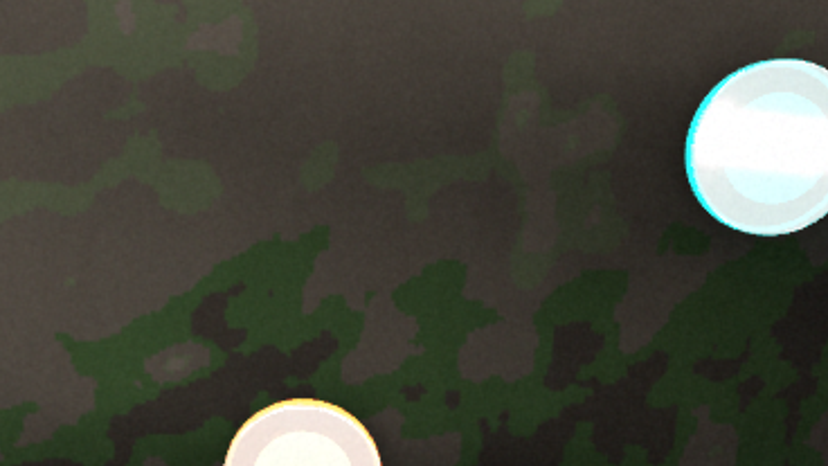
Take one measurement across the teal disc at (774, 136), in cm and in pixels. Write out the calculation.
True size ~ 2.8 cm
Endpoints: (774, 61), (774, 233)
Size in pixels = 233 - 61 = 172 px
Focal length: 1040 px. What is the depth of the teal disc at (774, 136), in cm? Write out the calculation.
Distance from the camera = focal length * true size / size in pixels = 1040 * 2.8 / 172 = 16.9 cm
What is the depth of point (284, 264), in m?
0.186
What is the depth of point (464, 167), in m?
0.182
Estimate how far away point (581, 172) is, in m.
0.183
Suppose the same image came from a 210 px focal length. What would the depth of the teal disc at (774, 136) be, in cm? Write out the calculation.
Distance from the camera = focal length * true size / size in pixels = 210 * 2.8 / 172 = 3.4 cm
